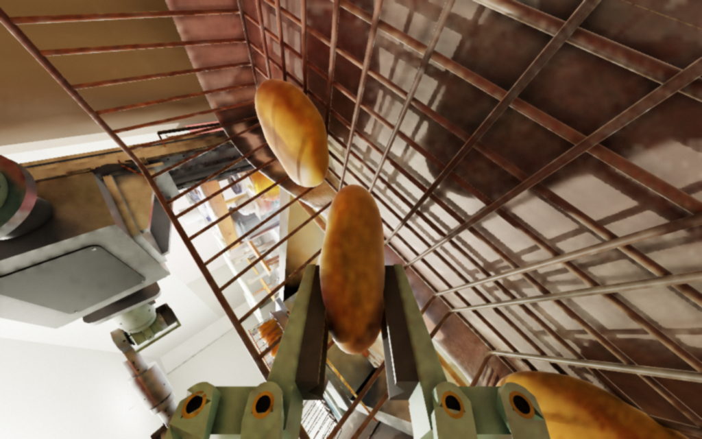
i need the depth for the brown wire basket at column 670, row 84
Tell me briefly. About 4.8 cm from the camera.
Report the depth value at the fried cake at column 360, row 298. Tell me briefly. Roughly 8.0 cm from the viewpoint.
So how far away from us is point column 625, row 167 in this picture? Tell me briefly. The depth is 6.0 cm.
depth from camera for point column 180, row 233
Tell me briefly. It's about 18.2 cm away.
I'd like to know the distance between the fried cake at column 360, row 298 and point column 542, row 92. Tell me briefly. That's roughly 10.9 cm.
